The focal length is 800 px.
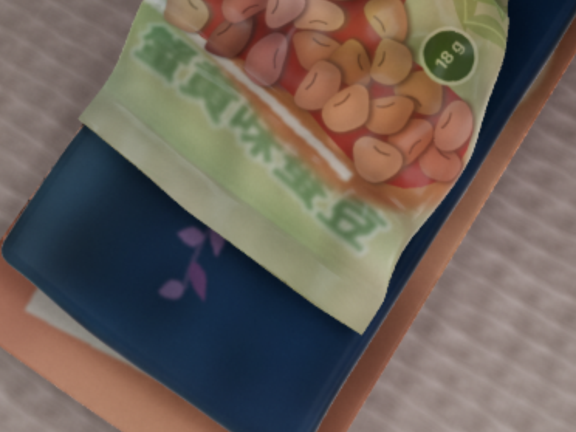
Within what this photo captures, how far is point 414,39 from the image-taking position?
0.164 metres

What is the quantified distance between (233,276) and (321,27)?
5.6 centimetres

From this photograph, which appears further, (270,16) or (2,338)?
(2,338)

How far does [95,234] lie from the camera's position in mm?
179

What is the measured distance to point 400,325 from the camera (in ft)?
0.617

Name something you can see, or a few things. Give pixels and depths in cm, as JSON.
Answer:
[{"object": "green snack bag", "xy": [394, 33], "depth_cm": 16.5}]

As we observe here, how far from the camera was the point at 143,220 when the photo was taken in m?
0.180

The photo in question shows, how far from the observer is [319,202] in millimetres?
164

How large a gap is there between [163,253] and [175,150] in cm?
2.3

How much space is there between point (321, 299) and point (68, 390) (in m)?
0.066

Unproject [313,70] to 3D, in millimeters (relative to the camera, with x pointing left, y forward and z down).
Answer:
(-5, 162, -29)

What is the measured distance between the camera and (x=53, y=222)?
18.0 cm

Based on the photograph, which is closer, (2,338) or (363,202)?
(363,202)

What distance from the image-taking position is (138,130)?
0.180m

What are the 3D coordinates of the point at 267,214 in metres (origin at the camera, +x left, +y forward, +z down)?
(0.004, 0.172, 0.000)

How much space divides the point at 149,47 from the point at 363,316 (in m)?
0.073

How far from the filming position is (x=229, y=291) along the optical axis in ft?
0.576
